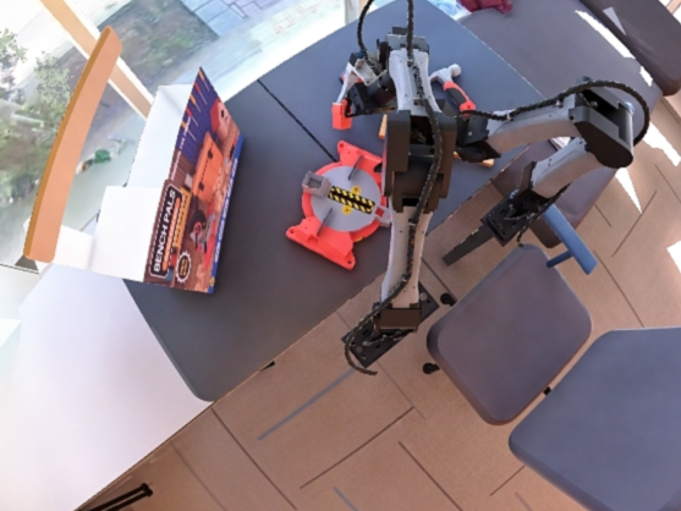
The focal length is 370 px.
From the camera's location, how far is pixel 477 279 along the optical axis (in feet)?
4.89

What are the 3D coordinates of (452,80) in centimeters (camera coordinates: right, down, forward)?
(30.8, -47.4, 88.4)

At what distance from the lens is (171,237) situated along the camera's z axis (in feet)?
1.93

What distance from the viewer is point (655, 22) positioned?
1146mm

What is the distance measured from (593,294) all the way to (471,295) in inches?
35.74

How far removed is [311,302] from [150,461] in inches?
52.52

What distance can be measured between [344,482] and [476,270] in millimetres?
1065

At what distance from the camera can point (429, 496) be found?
4.324 feet

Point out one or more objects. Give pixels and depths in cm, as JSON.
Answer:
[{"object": "toy product box", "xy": [195, 137], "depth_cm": 61.6}]

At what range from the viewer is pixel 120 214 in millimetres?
530

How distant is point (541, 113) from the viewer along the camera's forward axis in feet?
1.57

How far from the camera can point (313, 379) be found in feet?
4.71

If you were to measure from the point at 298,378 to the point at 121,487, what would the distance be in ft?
3.72

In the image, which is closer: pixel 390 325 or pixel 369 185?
pixel 390 325

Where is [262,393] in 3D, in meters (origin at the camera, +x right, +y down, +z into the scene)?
(-0.324, 0.575, 1.432)

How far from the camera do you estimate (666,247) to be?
147.3 cm

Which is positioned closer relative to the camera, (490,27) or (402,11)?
(402,11)
